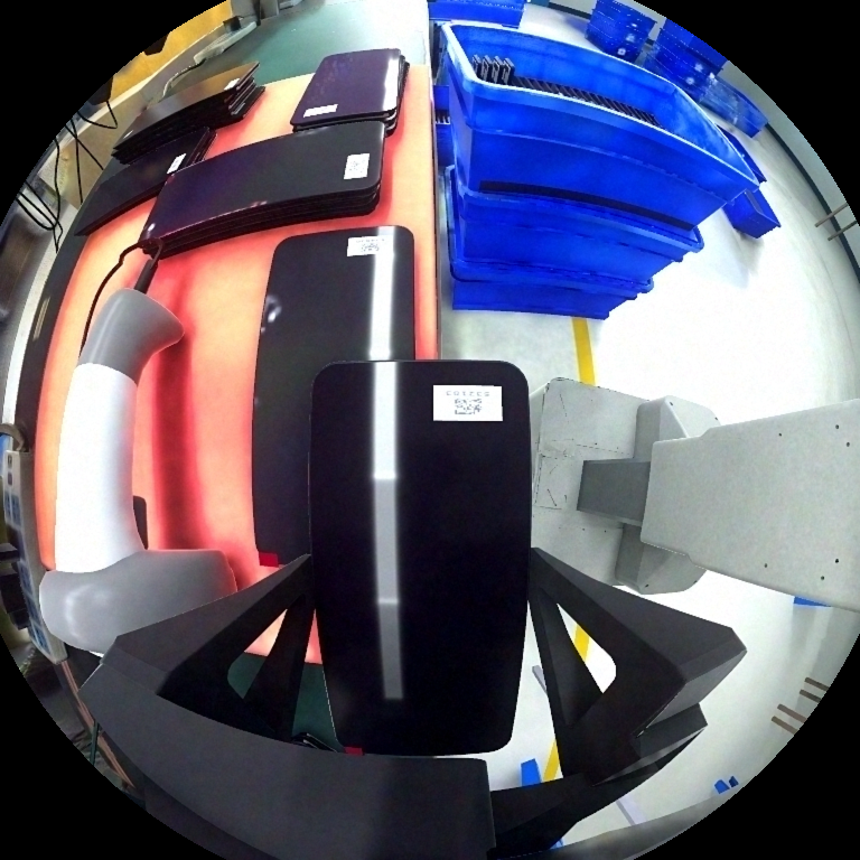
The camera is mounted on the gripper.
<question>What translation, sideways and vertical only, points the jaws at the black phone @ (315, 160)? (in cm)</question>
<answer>left: 6.1; up: 18.3</answer>
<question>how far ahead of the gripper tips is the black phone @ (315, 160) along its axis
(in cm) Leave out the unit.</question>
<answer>9.1</answer>
